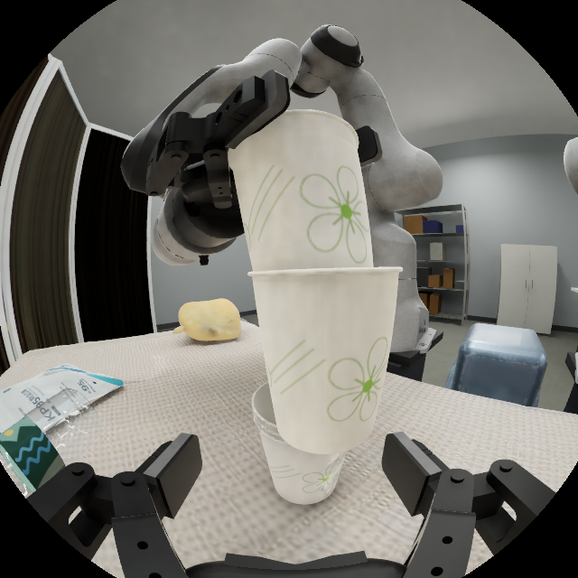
Query: Give the horizontal offset in the image from the fingertips to the spot at <423, 187>.
Result: right: 22.2 cm
Query: In this image, how far are the gripper's fingertips from the spot at <493, 352>?
Result: 44.6 cm
Query: 60 cm forward along the gripper axis — would that still leave it short of the spot at <400, 187>?
Result: nope
Query: What's the planar correction from the current tool axis to the spot at <400, 187>?
Result: right: 19.2 cm and up: 27.6 cm
